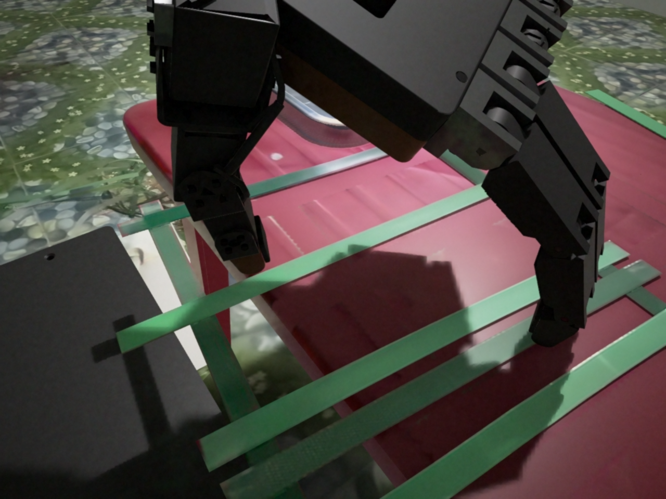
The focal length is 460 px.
**Length of the straight line joining the long green strip at pixel (641, 117) and the spot at pixel (523, 176)? (Unit: centimetres) Leave out the unit.**
37.6

**Check: the long green strip at pixel (641, 117) nearer than 22 centimetres to camera?**
no

**the depth at the spot at pixel (446, 58)? (Unit: centimetres) Leave out the unit.**
17.7

**What distance is the spot at pixel (445, 1) from the camera at? (Unit: centimetres) Leave out the unit.**
19.1

**Depth-wise, which is further back, the spot at pixel (94, 448) or the spot at pixel (564, 220)?**
spot at pixel (94, 448)

**In three-dimensional space, how far apart are the spot at pixel (479, 8) and the spot at pixel (564, 220)? (Unit: centimetres) Leave out the unit.**
9.8

**please estimate depth for the spot at pixel (479, 8)
(Unit: centimetres) Leave out the unit.**
19.8

**Let me know the depth of the spot at pixel (523, 176). (Unit: centimetres) Leave out the unit.**
17.7

